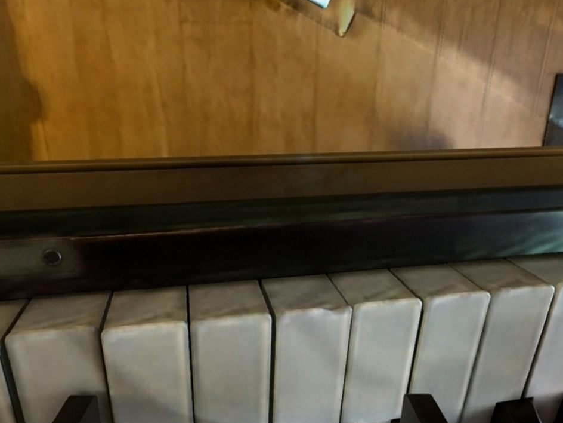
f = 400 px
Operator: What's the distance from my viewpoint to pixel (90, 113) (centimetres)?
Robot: 76.0 centimetres, roughly.
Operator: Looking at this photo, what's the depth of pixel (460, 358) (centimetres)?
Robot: The depth is 13.5 centimetres.
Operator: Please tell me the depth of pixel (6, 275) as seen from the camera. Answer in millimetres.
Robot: Pixel (6, 275) sits about 110 millimetres away.
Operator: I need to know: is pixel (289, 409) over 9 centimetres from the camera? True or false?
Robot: true
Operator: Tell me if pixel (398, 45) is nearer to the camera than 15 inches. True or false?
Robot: false
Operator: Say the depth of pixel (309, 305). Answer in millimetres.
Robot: The camera is 119 millimetres from pixel (309, 305).
